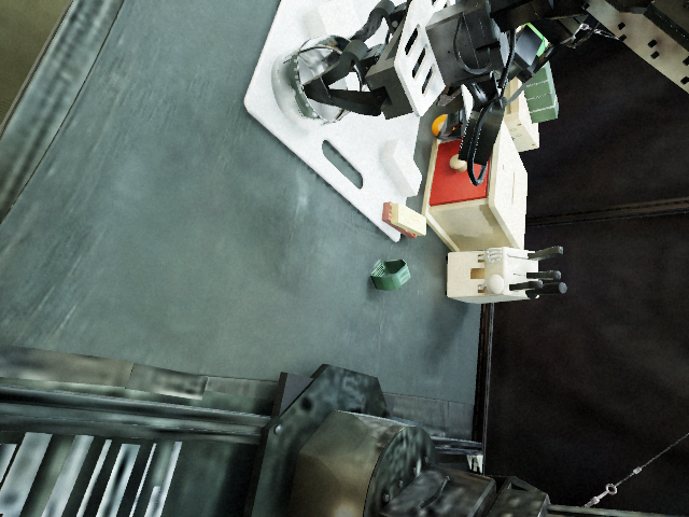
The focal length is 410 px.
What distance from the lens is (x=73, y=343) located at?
9.41 inches

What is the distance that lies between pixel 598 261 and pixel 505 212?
0.276m

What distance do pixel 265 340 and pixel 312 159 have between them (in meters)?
0.184

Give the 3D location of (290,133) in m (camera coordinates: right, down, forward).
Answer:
(-0.052, -0.119, 0.387)

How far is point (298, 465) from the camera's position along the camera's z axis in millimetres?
338

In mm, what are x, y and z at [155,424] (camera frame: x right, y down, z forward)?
(-121, 107, 261)

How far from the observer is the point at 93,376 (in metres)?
0.246

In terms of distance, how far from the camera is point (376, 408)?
1.434 feet

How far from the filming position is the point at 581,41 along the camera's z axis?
44.1 centimetres

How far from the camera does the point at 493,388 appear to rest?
0.755 meters

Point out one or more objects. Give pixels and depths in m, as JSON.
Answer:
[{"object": "toy sharpening steel", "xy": [553, 288], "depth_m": 0.550}, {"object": "yellow block", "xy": [412, 220], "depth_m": 0.528}, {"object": "shiny metal container", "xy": [293, 108], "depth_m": 0.368}]

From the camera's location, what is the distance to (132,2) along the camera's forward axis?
0.279 m

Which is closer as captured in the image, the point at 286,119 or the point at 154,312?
the point at 154,312

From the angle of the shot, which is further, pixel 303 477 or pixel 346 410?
pixel 346 410

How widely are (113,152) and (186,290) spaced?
4.10 inches

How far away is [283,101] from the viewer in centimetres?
36.8

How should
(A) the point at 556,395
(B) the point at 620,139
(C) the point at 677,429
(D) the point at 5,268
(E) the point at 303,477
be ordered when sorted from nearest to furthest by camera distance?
(D) the point at 5,268
(E) the point at 303,477
(C) the point at 677,429
(A) the point at 556,395
(B) the point at 620,139

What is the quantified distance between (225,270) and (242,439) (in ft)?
0.426
